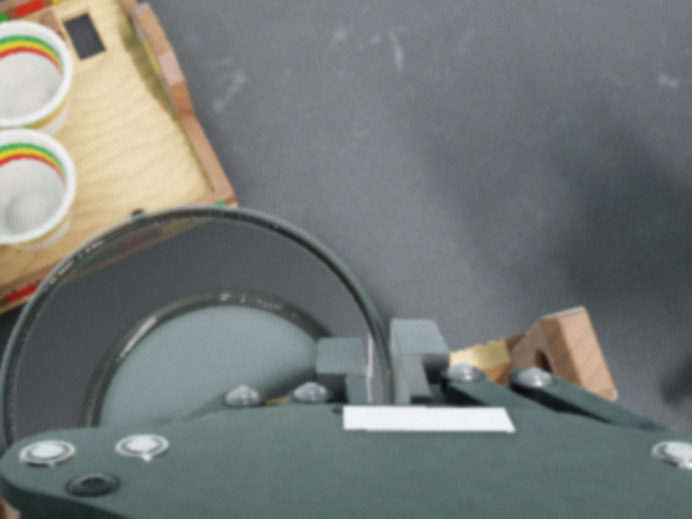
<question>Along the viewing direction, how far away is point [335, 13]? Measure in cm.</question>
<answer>38.2</answer>
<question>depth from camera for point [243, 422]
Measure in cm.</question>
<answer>11.9</answer>
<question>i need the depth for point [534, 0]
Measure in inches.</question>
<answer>15.2</answer>
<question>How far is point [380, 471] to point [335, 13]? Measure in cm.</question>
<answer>30.0</answer>
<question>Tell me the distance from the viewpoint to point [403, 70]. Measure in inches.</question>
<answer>14.8</answer>
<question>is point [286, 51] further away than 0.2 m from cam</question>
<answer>yep</answer>
